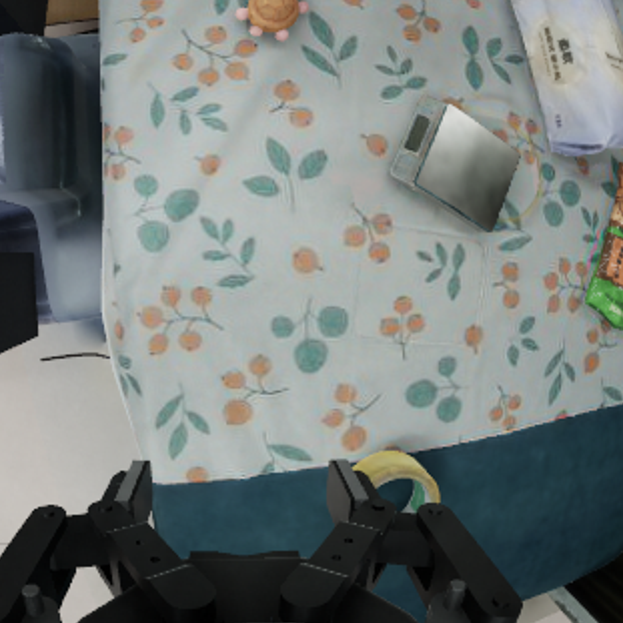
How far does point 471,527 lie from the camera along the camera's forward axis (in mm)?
516

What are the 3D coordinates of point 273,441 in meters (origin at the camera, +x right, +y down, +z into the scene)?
(-0.036, 0.128, 0.449)

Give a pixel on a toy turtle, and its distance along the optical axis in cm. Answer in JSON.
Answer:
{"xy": [277, 5], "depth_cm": 37.9}

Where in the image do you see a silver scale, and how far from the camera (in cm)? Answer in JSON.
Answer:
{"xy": [451, 179], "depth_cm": 43.8}

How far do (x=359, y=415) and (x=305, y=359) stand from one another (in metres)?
0.082

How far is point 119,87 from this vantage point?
382 mm

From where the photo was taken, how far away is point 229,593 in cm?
10.0

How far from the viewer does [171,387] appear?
1.387 ft

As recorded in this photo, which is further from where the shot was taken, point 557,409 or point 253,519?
point 557,409

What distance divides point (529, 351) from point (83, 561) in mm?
499

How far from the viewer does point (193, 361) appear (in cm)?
42.5

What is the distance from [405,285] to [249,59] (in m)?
0.266

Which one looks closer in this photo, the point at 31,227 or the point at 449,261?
the point at 449,261

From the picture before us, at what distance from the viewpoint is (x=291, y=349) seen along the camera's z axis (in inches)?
17.42

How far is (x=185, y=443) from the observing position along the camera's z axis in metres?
0.431

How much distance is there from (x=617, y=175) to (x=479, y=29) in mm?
248

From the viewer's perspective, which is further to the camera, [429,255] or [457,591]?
[429,255]

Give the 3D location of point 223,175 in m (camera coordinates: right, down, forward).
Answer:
(-0.078, -0.125, 0.412)

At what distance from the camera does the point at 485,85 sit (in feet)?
1.501
